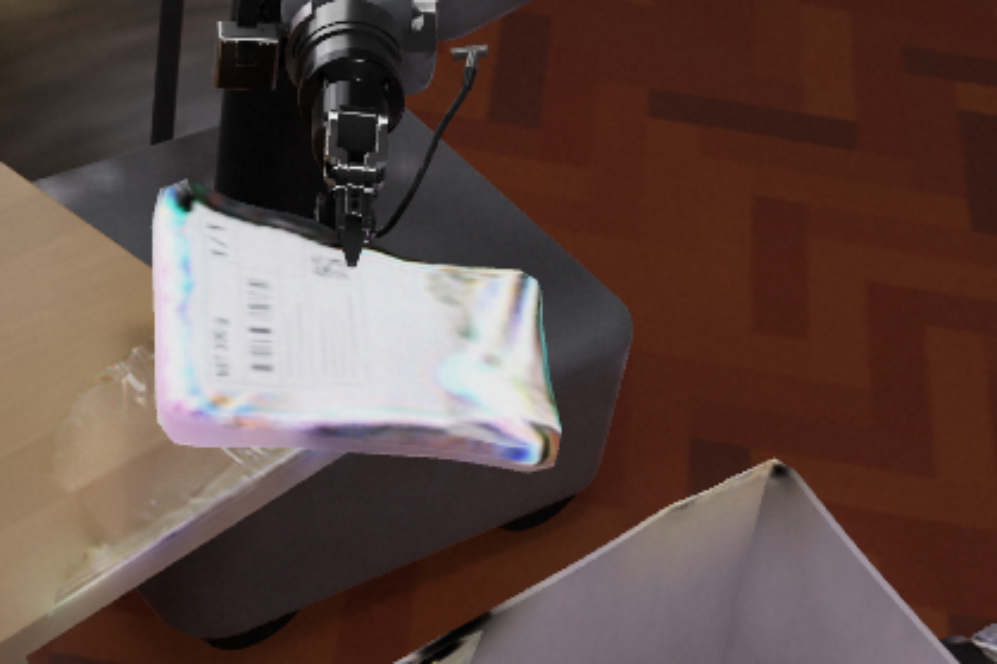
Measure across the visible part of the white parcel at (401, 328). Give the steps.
Actual size ≈ 23.0 cm
Edge pixels: (155, 310), (544, 339)
Apparent size = √((544 − 155)² + (339 − 310)²) = 390 px
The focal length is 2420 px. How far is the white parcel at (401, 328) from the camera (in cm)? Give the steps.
Depth = focal length × actual size / apparent size = 2420 × 23.0 / 390 = 142.7 cm
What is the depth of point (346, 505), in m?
2.205
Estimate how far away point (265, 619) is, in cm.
224.8
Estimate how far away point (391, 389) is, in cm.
135.6
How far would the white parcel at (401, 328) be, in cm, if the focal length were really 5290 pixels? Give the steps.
Depth = focal length × actual size / apparent size = 5290 × 23.0 / 390 = 312.0 cm
